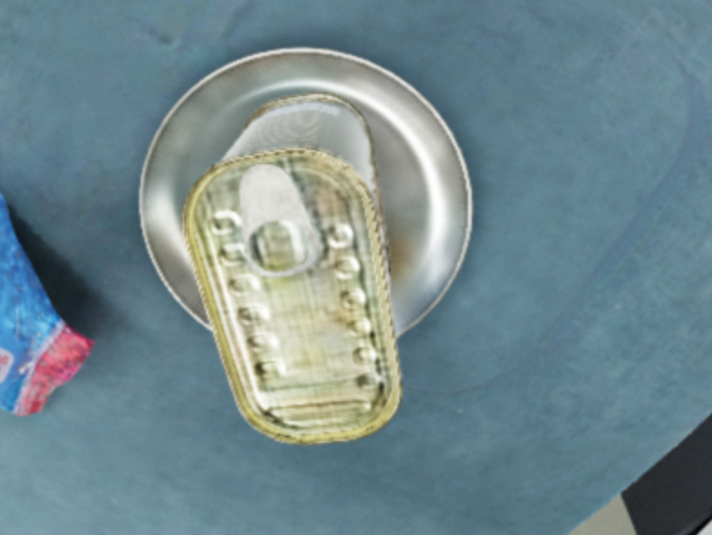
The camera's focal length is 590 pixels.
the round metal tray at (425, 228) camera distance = 25.5 centimeters.
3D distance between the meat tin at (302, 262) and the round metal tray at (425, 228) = 10.3 centimeters.
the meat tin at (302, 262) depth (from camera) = 16.3 centimeters.
